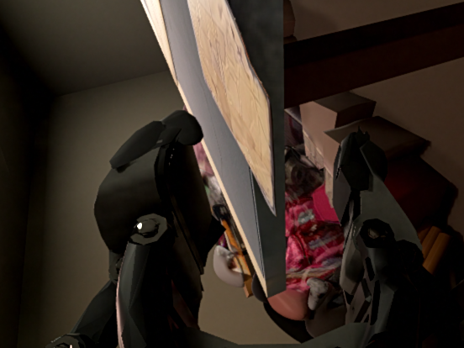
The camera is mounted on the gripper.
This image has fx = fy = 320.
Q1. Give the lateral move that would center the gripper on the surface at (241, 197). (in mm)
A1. left: 26 mm

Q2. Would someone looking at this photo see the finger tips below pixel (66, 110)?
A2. yes

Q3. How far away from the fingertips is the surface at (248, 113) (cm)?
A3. 3.3 cm

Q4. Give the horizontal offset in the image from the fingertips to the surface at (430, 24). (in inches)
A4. right: 9.2 in

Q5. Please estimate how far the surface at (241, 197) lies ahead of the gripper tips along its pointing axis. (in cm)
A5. 8.1 cm

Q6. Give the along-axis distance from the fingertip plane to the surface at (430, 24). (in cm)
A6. 35.9 cm

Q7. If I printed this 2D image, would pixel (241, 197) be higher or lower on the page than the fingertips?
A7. lower

